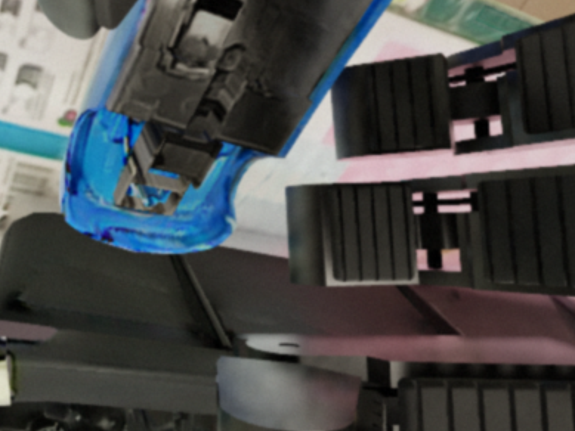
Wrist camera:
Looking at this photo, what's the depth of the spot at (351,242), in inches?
4.8 in
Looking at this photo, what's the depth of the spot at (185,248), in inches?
6.0 in
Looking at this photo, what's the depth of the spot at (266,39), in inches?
4.8 in
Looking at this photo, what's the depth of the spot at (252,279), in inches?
9.1 in
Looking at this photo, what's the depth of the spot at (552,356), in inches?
3.5 in
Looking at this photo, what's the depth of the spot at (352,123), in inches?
5.4 in
